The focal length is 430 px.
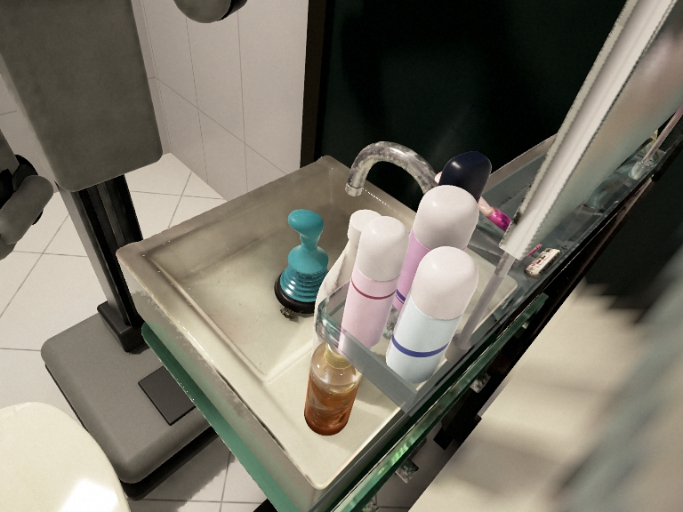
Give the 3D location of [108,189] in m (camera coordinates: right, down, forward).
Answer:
(-0.452, -0.129, 0.844)

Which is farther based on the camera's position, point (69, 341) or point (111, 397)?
point (69, 341)

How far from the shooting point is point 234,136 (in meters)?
1.611

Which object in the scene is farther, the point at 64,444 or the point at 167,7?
the point at 167,7

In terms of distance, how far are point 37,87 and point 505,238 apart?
2.066 ft

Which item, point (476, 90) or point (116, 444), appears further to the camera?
point (116, 444)

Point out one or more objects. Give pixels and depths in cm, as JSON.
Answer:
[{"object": "teal plunger", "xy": [298, 290], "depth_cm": 63.7}, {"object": "white roll-on bottle", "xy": [412, 356], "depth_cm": 22.9}, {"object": "green glass strip", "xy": [384, 466], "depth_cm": 44.9}, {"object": "pink roll-on bottle", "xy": [375, 306], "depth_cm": 23.1}, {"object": "reddish-brown liquid bottle", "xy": [323, 404], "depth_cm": 39.3}]

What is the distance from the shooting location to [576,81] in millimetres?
688

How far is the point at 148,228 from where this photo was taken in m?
1.749

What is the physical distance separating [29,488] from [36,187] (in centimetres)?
55.0

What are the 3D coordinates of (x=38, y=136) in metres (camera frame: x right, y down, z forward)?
(-0.414, -0.164, 0.593)

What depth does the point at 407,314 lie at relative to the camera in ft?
0.713

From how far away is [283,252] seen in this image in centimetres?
71.1

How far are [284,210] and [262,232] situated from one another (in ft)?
0.179

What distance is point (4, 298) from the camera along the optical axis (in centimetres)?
144.9

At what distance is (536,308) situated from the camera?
0.629 meters

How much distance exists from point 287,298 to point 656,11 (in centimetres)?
58.5

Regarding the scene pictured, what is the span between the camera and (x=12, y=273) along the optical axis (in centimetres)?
152.2
